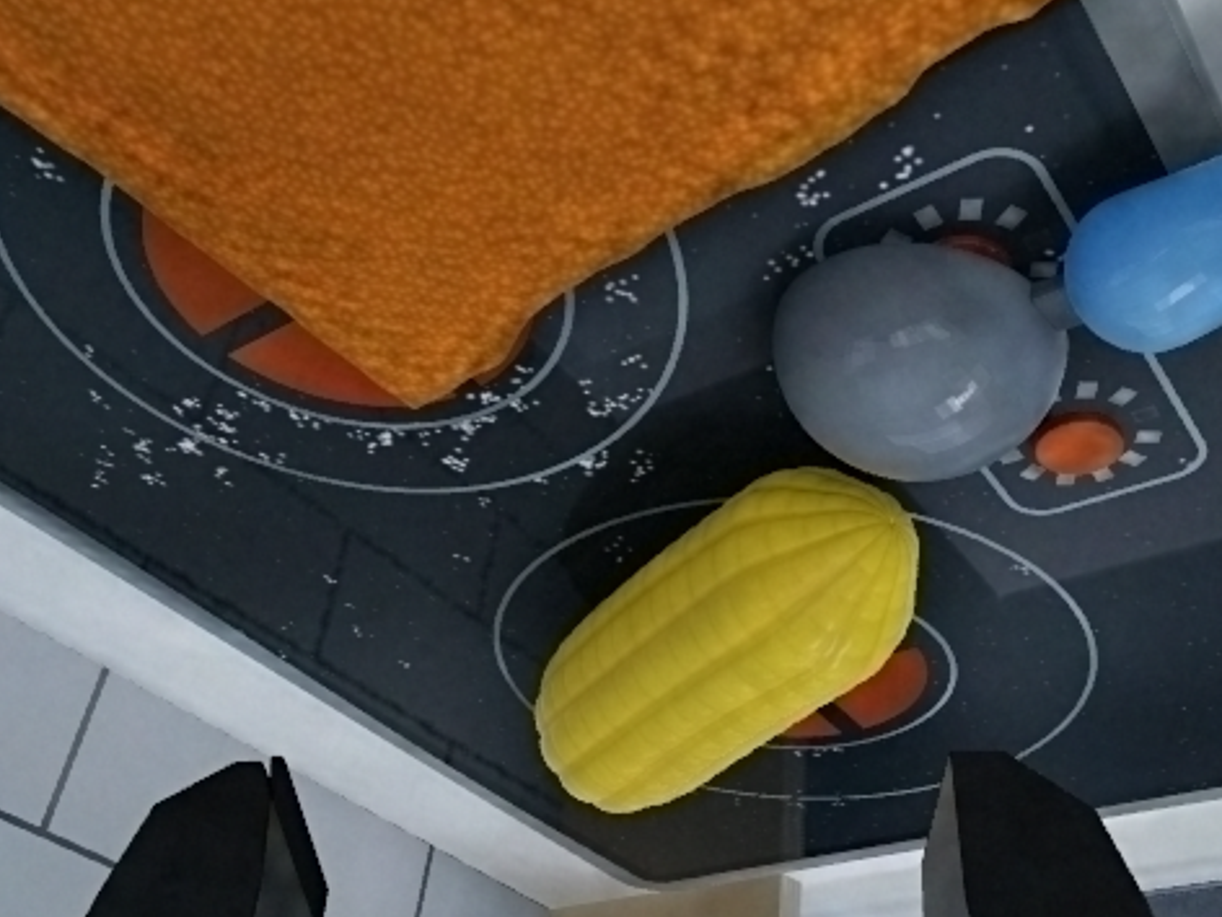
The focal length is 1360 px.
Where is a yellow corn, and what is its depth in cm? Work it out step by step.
Position in the image: (640, 713)
Endpoints: (662, 552), (792, 725)
Apparent size = √((792 − 662)² + (725 − 552)²) = 216 px
True size ≈ 3.1 cm
Distance from the camera = focal length × true size ÷ apparent size = 1360 × 3.1 ÷ 216 = 19.5 cm
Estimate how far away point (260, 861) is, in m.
0.102
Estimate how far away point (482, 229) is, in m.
0.153
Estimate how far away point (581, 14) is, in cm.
12.9
